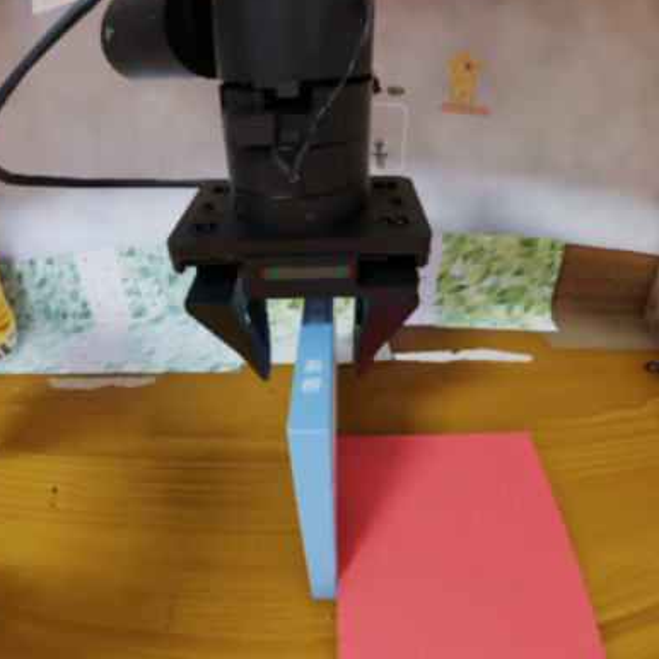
camera to the book near x=318, y=427 distance pls
Round it.
about 0.15 metres
Compare the depth of the spot at x=316, y=509 and the spot at x=453, y=65. Which is farther?
the spot at x=453, y=65
What's the distance from my viewpoint to the spot at x=338, y=543? Round it.
about 0.25 metres
what is distance of the spot at x=169, y=388 to the camera
Round it.
about 0.41 metres
Which of the spot at x=402, y=429 and the spot at x=472, y=622 is at the greater distance from the camera?
the spot at x=402, y=429
How far off is the spot at x=209, y=441 from whoever took this picture? Round it.
about 0.36 metres
